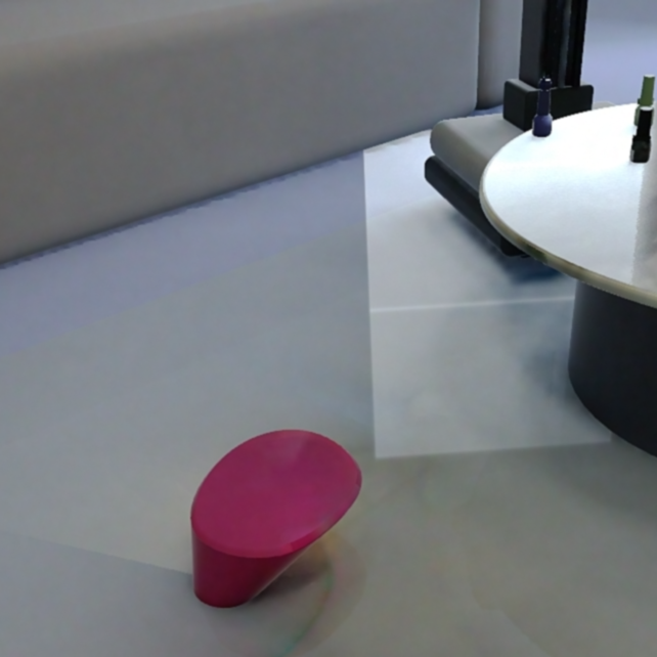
- What's the pink stool's width? Tell me briefly.
- Edge to edge, the pink stool spans about 244 millimetres.
